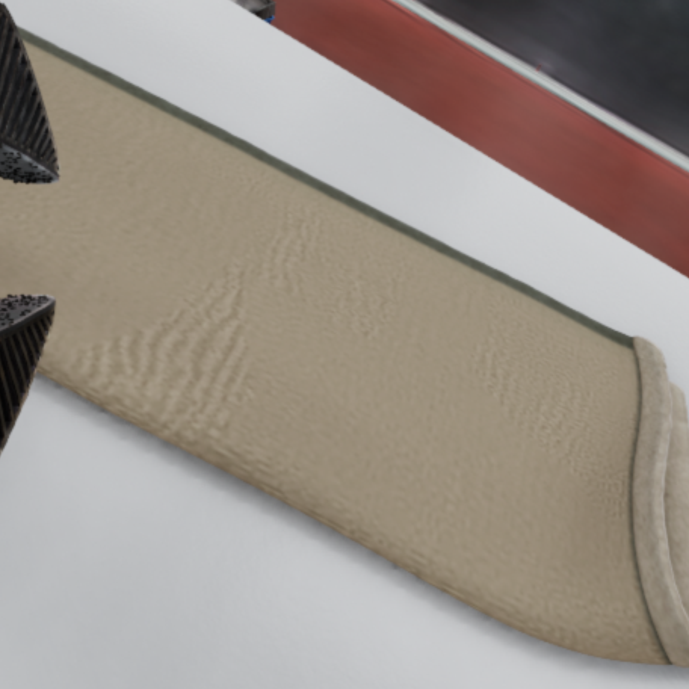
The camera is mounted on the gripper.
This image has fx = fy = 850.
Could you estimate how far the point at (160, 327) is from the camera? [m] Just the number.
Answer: 0.297
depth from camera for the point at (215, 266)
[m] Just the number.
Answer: 0.329
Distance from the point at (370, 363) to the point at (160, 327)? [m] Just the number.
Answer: 0.081
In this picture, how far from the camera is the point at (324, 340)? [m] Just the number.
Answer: 0.327
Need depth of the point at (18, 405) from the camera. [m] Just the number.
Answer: 0.175
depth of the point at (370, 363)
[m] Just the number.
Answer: 0.329
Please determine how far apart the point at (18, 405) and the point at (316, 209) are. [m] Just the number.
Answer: 0.223
